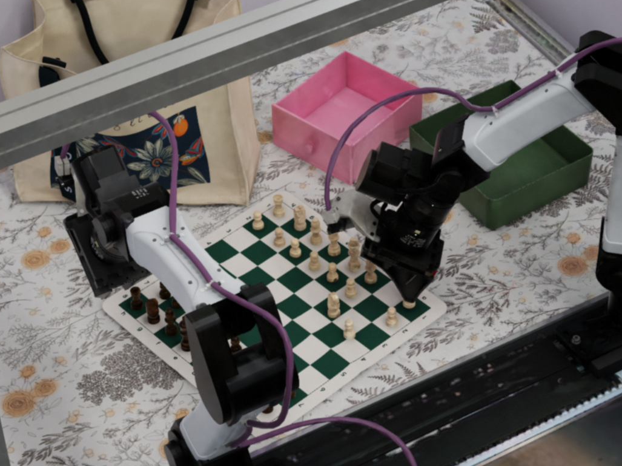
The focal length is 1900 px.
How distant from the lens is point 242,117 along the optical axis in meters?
2.700

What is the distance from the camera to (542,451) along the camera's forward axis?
2.356 metres

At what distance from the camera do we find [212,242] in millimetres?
2647

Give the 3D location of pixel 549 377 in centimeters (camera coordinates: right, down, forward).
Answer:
(30.7, 18.6, 244.2)

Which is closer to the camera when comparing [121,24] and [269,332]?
[269,332]

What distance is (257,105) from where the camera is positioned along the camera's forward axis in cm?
286.6

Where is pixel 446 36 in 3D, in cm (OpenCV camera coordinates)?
(21.2, -30.9, 297.5)

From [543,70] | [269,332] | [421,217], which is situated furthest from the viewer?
[543,70]

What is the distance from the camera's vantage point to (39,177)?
2.708 meters

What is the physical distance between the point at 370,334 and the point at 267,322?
0.585 metres

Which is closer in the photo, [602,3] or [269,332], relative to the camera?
[269,332]

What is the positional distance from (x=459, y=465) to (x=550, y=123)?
0.438m

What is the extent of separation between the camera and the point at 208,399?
6.451 ft

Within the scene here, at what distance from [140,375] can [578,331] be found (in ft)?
1.876

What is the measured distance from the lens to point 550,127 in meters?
2.259

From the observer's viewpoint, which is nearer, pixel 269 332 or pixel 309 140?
pixel 269 332

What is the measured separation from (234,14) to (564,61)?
58.8 centimetres

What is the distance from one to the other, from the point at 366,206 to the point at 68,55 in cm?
56.1

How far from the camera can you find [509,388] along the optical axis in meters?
2.432

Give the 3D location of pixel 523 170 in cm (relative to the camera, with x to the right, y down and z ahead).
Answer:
(30.6, -8.9, 273.6)

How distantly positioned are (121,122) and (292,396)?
1.080 metres

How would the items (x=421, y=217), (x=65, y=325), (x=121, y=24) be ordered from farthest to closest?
(x=121, y=24)
(x=65, y=325)
(x=421, y=217)

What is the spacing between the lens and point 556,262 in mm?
2602
